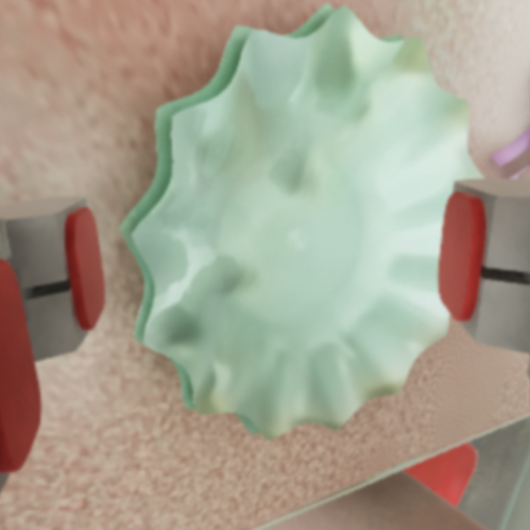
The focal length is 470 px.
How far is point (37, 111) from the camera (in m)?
0.18
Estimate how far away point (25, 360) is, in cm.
7.9
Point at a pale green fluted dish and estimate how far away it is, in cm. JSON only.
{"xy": [302, 207], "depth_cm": 24.3}
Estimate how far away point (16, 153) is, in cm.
18.0
